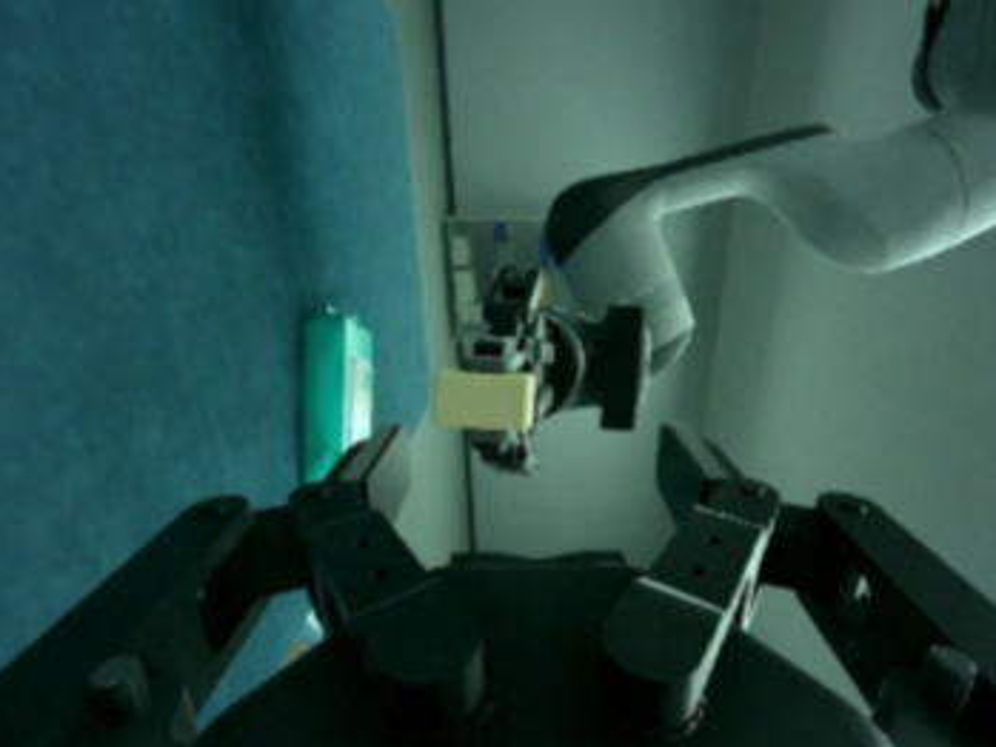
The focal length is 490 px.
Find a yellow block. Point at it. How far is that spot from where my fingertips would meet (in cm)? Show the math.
Where the fingertips would meet: at (534, 448), depth ≈ 15.3 cm
Yellow block: at (492, 397), depth ≈ 20.8 cm
Ahead = object depth − fingertip depth = 20.8 − 15.3 = 5.5 cm
Right of the fingertips ≈ -1.8 cm
Down from the fingertips ≈ -1.7 cm
Straight-line distance = √(ahead² + right² + down²) = √(5.5² + (-1.8)² + (-1.7)²) = 6.0 cm
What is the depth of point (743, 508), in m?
0.098
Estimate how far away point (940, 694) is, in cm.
6.4
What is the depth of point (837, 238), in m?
0.413
